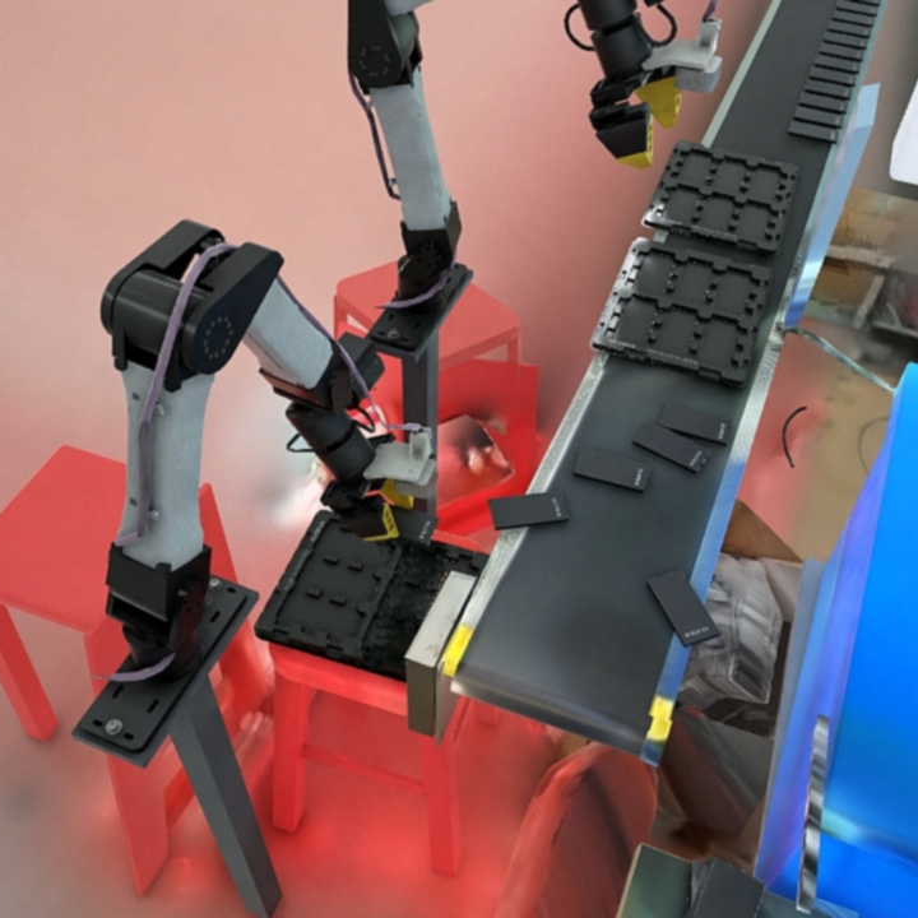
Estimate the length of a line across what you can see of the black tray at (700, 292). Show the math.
Physical size ≈ 22.1 cm
Opposite edges: (610, 292), (759, 329)
Size in pixels = √((759 - 610)² + (329 - 292)²) = 154 px
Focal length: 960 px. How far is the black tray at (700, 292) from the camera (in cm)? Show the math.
Depth = focal length × physical size / size in pixels = 960 × 22.1 / 154 = 137.8 cm
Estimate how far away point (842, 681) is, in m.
0.882
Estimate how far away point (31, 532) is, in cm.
137.5
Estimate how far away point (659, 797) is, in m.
1.653
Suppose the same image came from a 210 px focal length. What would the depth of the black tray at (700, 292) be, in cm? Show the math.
Depth = focal length × physical size / size in pixels = 210 × 22.1 / 154 = 30.1 cm
